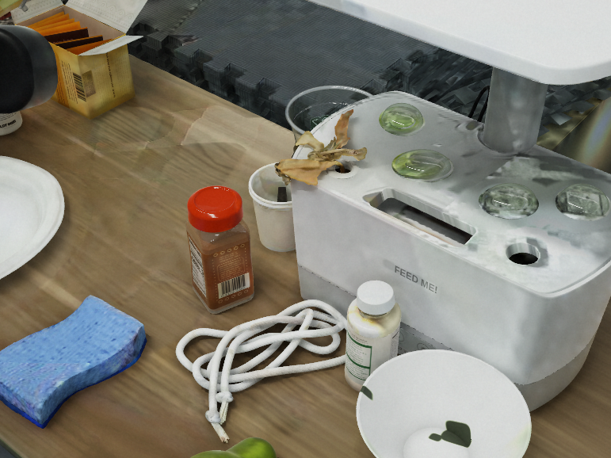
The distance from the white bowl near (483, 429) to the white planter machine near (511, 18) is 30.0 cm.
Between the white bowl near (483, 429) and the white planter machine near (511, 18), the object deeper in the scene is the white bowl.
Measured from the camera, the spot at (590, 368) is 67.8 cm away.
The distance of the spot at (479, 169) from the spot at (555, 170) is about 5.9 cm.
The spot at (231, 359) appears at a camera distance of 66.3 cm.
